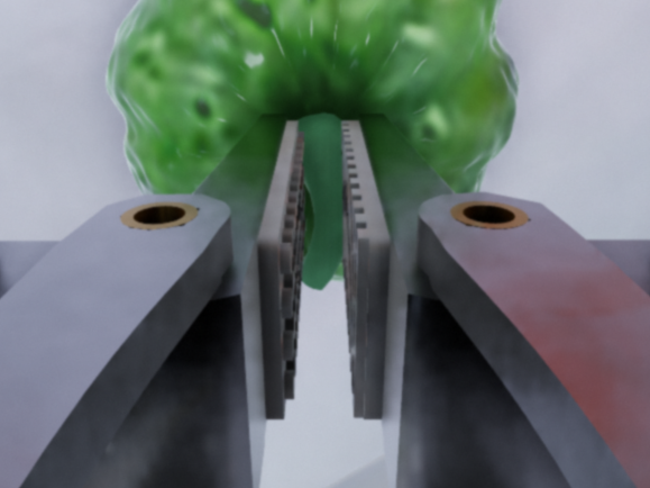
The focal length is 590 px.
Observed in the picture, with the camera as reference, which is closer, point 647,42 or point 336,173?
point 336,173

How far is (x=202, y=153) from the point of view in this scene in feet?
0.360

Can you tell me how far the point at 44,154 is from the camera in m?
0.161

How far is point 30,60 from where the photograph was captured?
5.94 inches

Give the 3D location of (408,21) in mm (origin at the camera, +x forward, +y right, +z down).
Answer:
(102, 14, -38)

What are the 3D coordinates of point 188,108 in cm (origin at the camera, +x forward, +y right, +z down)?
(10.5, -2.4, -2.4)

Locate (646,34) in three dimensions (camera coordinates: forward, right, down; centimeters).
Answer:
(14.9, 8.0, -5.2)

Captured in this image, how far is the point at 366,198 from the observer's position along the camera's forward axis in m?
0.067

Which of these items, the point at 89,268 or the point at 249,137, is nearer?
the point at 89,268

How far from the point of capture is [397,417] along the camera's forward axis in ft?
0.168

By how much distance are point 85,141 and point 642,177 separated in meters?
0.152

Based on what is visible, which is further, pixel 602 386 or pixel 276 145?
pixel 276 145

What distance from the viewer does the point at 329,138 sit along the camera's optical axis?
0.343 ft

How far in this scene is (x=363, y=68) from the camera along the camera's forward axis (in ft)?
0.335

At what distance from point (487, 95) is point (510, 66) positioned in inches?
0.44

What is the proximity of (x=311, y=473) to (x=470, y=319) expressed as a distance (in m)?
0.186

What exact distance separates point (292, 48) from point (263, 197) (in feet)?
0.151

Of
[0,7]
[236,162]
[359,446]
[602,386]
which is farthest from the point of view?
[359,446]

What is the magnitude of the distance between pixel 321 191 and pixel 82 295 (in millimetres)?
69

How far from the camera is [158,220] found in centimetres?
4.9

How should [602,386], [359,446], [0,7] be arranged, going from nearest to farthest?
1. [602,386]
2. [0,7]
3. [359,446]

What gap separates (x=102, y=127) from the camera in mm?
158
